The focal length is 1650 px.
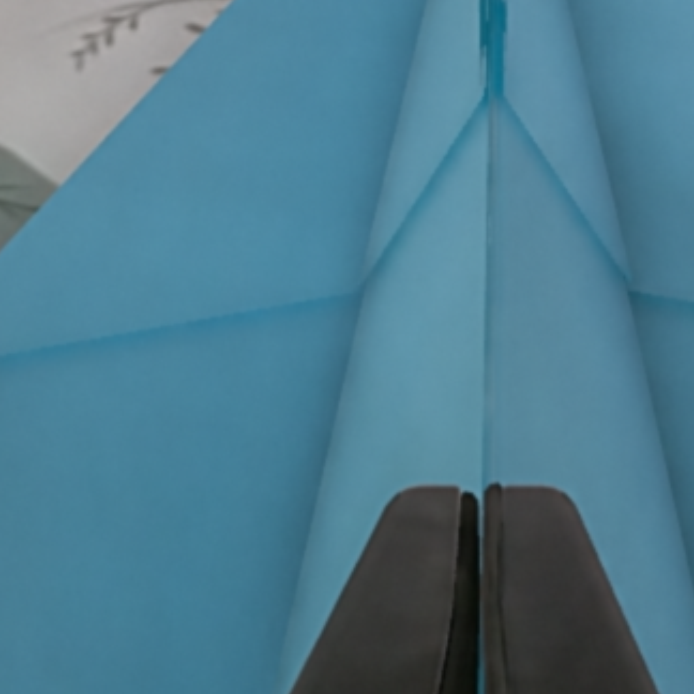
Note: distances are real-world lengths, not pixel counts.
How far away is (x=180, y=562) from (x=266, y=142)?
57 millimetres

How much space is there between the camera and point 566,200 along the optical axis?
0.189 m

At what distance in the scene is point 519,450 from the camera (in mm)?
149

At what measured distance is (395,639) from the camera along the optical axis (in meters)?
0.086

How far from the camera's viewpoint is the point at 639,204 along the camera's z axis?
0.201 m

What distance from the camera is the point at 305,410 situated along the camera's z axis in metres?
0.192

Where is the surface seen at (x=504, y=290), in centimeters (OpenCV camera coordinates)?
(1.5, -0.6, 16.1)

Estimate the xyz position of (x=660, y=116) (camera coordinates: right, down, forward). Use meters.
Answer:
(0.039, -0.029, 0.208)

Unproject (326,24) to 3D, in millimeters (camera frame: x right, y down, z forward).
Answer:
(-2, -41, 220)

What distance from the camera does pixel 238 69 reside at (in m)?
0.217

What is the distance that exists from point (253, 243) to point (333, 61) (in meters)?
0.029

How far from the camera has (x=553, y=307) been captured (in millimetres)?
172

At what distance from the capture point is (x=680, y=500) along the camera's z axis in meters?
0.182

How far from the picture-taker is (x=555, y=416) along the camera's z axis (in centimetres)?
16.0
